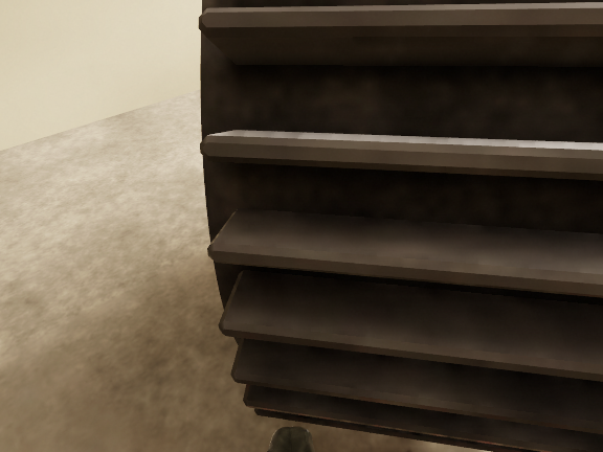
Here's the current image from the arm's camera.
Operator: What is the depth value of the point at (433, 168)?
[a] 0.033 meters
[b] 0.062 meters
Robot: b
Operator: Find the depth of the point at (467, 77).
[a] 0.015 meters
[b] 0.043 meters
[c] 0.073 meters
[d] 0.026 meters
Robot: c
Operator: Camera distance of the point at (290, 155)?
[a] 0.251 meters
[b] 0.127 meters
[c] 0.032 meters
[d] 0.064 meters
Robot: d
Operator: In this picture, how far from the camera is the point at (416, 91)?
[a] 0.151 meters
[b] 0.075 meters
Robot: b
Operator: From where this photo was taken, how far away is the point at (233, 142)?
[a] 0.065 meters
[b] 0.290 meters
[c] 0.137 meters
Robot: a
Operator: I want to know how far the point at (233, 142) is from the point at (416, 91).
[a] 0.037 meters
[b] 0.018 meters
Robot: a
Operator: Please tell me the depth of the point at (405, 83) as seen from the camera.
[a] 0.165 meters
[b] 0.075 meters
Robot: b
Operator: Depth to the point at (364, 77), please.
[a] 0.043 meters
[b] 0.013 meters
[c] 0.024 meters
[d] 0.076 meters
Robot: d
